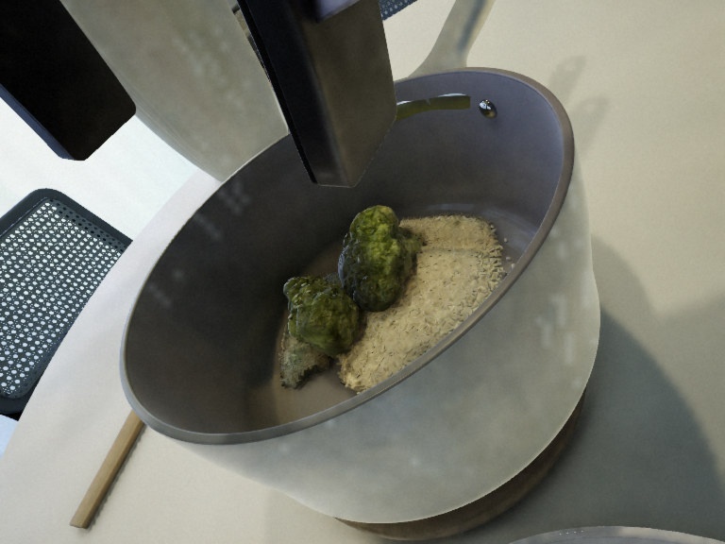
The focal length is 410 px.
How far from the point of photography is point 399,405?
0.331 ft

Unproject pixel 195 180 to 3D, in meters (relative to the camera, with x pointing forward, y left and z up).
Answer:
(0.691, 0.279, 0.152)

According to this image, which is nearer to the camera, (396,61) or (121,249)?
(396,61)

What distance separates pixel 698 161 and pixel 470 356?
0.239m

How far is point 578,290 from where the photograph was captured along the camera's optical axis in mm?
128

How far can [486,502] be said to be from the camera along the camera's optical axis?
0.172 metres

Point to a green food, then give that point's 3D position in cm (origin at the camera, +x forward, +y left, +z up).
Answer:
(368,252), at (24.4, -0.4, 1.1)

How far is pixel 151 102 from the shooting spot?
497 millimetres

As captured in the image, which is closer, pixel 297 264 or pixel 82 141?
pixel 82 141

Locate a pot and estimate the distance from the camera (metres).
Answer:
[345,441], 0.106 metres

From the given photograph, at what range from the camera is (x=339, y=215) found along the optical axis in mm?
289

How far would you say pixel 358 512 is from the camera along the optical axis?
15.2 centimetres

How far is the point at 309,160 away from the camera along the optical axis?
6.3 centimetres

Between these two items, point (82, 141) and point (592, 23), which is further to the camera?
point (592, 23)

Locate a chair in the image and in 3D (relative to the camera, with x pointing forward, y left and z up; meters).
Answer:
(8, 404), at (0.764, 0.655, -0.245)

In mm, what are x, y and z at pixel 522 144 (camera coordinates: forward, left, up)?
(192, -74, 59)

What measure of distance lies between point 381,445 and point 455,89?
0.171m

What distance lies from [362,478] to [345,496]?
1.9cm

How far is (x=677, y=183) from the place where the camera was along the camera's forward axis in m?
0.241

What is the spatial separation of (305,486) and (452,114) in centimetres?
18.7
